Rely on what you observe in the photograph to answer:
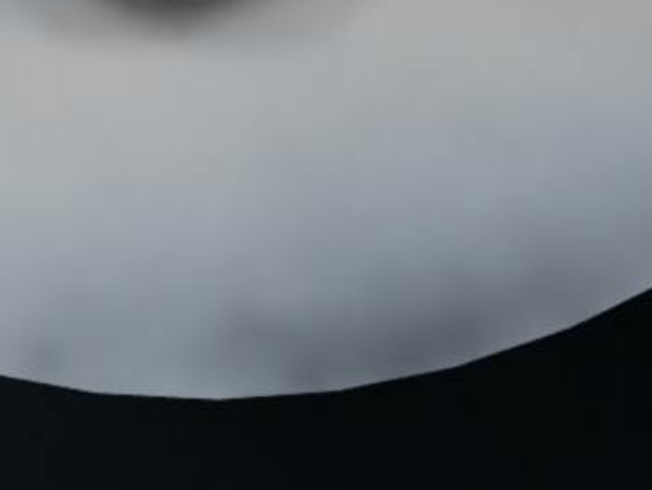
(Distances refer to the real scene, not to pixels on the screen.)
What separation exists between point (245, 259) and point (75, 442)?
69mm

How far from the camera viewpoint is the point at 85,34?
0.194 feet

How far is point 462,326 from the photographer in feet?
0.204

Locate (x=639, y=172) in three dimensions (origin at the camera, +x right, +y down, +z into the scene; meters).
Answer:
(0.015, -0.003, 0.061)

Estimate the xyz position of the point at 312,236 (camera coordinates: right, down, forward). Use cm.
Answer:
(-0.1, 0.0, 6.1)

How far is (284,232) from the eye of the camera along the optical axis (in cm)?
6.1

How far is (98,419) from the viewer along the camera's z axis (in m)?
0.124

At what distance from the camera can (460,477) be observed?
12.7 cm

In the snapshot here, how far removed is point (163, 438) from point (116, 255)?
0.220 ft

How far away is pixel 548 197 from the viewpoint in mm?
61

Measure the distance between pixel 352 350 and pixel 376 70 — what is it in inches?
0.54

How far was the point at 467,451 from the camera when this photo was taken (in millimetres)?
126

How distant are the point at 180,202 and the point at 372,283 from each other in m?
0.010

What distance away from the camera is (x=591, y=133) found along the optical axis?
0.061m

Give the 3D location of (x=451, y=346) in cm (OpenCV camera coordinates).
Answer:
(0.6, 0.5, 6.2)

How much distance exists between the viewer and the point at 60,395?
0.123 meters
